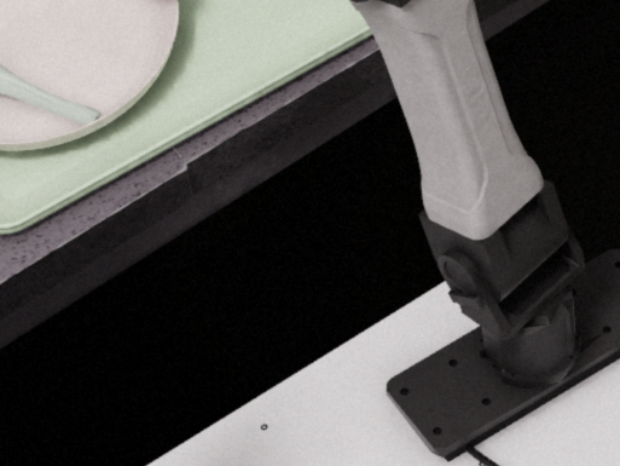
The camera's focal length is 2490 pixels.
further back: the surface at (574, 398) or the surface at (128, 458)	surface at (128, 458)
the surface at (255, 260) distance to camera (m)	1.95
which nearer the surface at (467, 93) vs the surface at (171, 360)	surface at (467, 93)
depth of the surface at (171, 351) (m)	1.96
